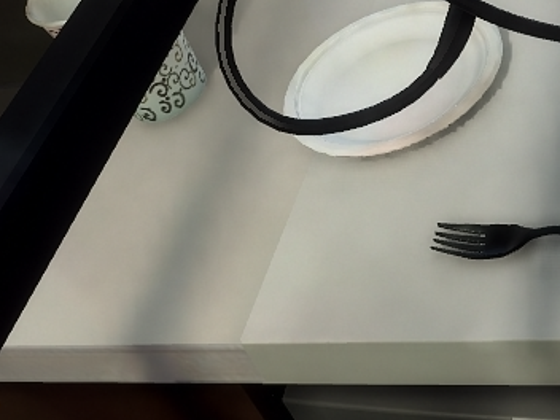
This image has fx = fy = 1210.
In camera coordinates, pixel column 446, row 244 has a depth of 26 inches.
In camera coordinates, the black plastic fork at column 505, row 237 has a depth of 26 inches.
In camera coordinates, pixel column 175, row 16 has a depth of 14 inches.
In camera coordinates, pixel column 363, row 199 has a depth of 29 inches.
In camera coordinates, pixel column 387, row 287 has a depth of 27 inches.
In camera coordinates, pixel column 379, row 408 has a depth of 27 inches.
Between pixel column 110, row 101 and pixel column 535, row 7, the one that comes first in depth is pixel column 110, row 101.
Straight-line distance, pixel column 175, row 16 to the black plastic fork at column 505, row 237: 14 inches.
